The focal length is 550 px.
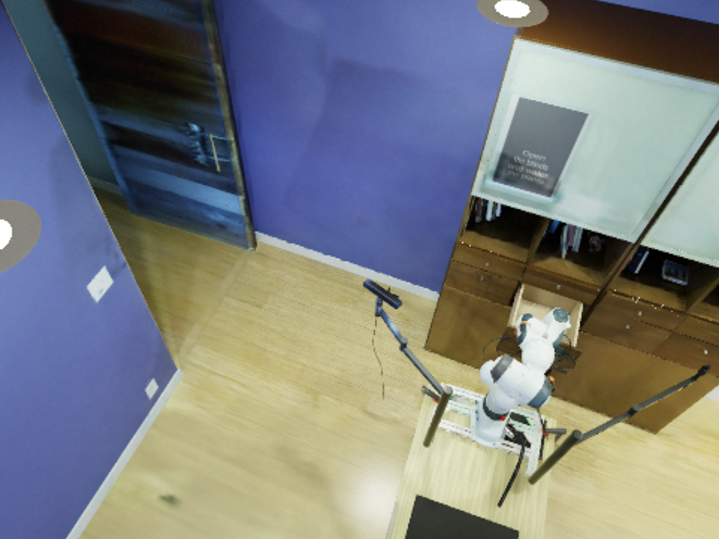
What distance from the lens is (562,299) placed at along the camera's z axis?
9.402 ft

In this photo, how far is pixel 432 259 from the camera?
3528 millimetres

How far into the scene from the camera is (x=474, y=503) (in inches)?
92.81

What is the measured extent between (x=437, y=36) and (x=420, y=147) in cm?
61.6

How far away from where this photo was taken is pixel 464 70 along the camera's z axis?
2.475 meters

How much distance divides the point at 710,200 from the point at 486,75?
40.29 inches

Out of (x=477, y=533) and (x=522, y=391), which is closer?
(x=522, y=391)

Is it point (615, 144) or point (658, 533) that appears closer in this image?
point (615, 144)

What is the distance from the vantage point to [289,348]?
3570mm

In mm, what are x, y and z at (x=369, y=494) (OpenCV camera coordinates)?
(54, 1243, 3047)

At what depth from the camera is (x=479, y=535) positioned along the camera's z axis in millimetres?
2200

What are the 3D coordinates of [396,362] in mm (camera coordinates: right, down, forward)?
(236, 594, 3549)

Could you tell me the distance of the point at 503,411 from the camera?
2398mm

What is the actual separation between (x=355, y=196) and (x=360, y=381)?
115.6 cm

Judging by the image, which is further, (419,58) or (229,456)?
(229,456)

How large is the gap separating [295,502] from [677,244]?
226.1 centimetres

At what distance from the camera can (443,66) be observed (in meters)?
2.495
